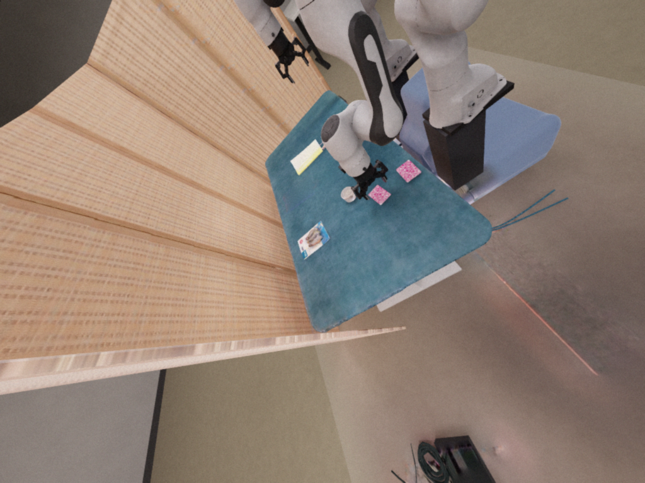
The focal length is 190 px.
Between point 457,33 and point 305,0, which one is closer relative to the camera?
point 305,0

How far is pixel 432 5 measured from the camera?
41.3cm

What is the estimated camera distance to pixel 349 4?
349 millimetres

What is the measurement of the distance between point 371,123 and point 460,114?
0.40 meters

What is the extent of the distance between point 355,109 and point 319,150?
65.8 cm

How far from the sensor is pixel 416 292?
4.053ft

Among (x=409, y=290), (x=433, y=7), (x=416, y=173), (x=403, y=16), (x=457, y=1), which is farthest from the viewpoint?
(x=409, y=290)

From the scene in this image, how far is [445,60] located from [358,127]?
308 mm

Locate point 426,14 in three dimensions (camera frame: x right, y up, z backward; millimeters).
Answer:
(238, 523, -436)

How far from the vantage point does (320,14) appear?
356 mm

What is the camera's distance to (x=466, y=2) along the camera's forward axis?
15.10 inches

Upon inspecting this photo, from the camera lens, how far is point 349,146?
1.751ft

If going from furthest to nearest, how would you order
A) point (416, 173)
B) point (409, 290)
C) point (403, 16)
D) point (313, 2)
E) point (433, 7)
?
point (409, 290) → point (416, 173) → point (403, 16) → point (433, 7) → point (313, 2)

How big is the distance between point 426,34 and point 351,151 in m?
0.36

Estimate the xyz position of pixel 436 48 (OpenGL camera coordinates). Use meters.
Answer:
(0.316, 0.536, -0.525)

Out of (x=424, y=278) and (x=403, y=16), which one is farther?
(x=424, y=278)

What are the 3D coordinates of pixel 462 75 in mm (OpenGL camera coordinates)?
(416, 492, -562)

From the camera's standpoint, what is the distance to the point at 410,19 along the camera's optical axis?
0.49m

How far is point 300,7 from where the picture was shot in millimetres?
365

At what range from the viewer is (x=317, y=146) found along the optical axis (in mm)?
1163

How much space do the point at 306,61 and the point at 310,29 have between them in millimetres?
604

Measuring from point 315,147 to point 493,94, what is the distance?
82.1 centimetres

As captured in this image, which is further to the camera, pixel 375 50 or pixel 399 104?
pixel 399 104
